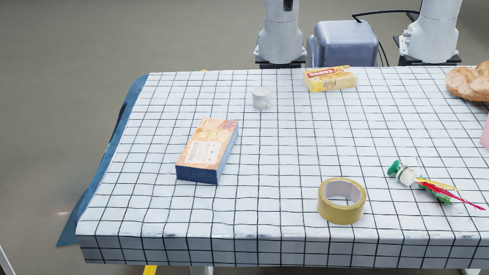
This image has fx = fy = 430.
Input: Can you see whether the yellow tape roll at pixel (348,188) or the yellow snack box at pixel (315,85) is farther from the camera?
Output: the yellow snack box
Input: Judging by the image, how wide do you think the yellow tape roll at pixel (348,188) is? Report lengths in cm.
Output: 9.5 cm
Input: Give the depth of the teddy bear at pixel (478,89) relative to the camera. Report lengths in cm.
Output: 108.5 cm
